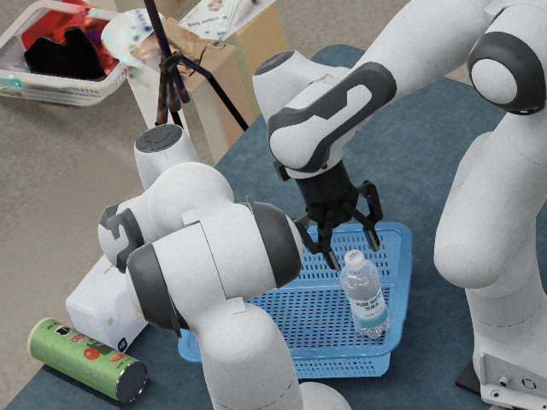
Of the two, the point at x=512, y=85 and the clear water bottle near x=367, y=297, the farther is the clear water bottle near x=367, y=297.
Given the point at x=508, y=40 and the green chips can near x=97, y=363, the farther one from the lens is the green chips can near x=97, y=363.
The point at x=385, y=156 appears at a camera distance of 3.74 meters.
